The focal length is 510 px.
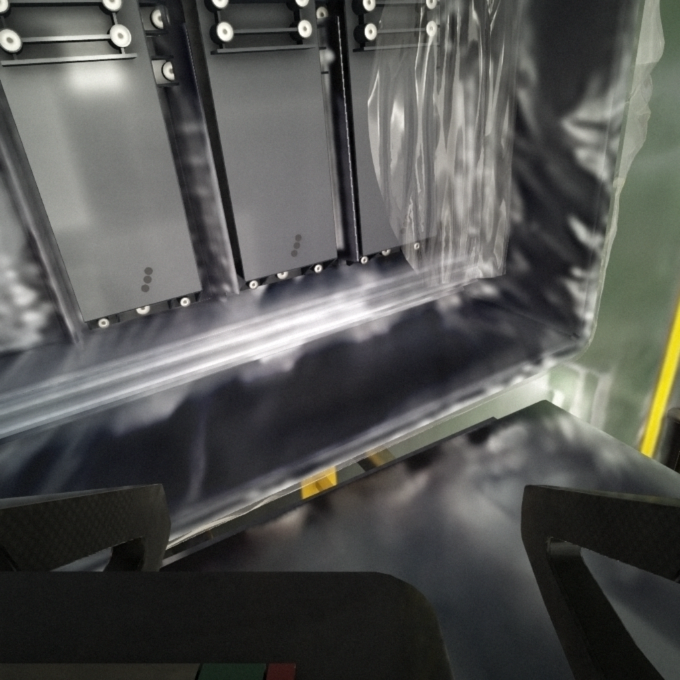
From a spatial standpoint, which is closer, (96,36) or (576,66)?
(96,36)

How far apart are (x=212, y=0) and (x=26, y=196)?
16.1cm

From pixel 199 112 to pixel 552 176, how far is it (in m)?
0.258

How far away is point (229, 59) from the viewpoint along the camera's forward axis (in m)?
0.314

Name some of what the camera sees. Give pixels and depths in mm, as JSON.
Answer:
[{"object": "clear plastic liner film", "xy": [453, 143], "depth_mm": 385}]

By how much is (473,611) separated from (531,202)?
0.302 m

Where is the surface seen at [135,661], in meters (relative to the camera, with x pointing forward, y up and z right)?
(0.030, -0.019, -0.012)

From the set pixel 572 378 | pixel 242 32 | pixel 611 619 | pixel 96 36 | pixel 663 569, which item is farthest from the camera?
pixel 572 378

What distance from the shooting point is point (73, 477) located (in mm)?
312

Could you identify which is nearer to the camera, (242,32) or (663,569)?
(663,569)

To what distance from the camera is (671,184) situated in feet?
5.373

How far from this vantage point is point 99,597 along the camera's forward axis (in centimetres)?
3.6

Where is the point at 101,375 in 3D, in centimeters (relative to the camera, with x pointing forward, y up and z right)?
(33.1, -2.3, -15.6)

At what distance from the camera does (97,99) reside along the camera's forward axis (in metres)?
0.290

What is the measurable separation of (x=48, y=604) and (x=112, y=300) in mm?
327

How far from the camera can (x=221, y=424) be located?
347 millimetres

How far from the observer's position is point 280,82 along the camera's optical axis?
0.335m

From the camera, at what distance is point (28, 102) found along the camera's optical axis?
0.274 metres
